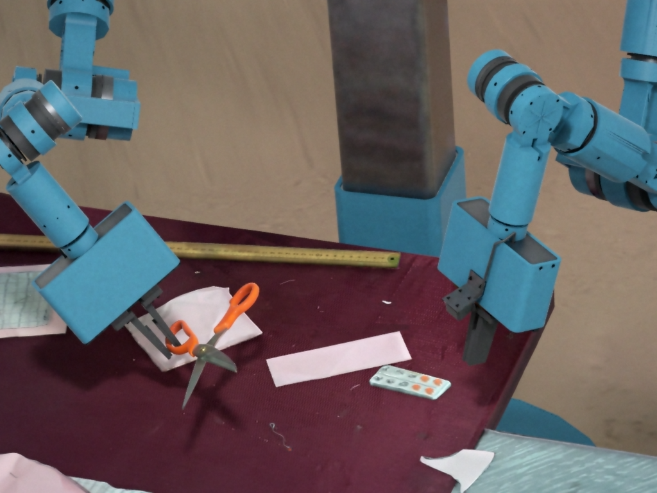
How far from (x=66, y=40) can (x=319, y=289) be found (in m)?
0.431

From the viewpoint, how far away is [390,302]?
3124 mm

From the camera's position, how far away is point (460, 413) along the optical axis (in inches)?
115.17

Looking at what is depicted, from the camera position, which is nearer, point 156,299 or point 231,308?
point 231,308

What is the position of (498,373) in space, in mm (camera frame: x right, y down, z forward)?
(196, 146, 2985)

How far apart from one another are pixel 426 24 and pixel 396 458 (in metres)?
0.597

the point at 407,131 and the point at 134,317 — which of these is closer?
the point at 134,317

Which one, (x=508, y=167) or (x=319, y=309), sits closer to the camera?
(x=508, y=167)

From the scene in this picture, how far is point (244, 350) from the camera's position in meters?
3.061

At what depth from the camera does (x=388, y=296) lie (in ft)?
10.282

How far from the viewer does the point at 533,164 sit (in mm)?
2686

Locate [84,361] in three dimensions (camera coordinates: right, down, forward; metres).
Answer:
(-0.290, 0.137, 3.067)

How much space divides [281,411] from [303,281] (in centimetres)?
26.6

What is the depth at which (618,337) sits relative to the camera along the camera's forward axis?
4.455 meters

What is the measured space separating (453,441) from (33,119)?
588mm

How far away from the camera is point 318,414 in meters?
2.945

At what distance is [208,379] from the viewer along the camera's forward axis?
3.017 m
